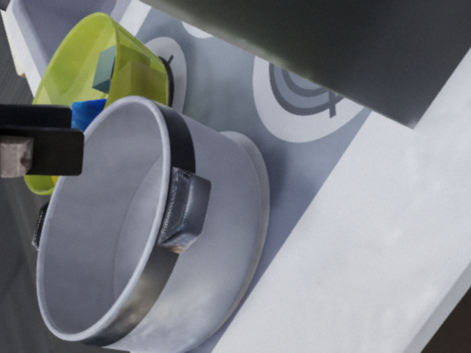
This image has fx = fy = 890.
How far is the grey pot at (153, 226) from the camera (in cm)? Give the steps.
Physical size: about 11.7 cm
Edges: (90, 346), (205, 125)
Apparent size = sqrt((205 - 90)^2 + (346 - 125)^2) = 249 px
Distance from the camera = focal length * physical size / apparent size = 890 * 11.7 / 249 = 41.8 cm
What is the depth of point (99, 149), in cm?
48.5
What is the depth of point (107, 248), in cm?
50.2
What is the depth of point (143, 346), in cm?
42.3
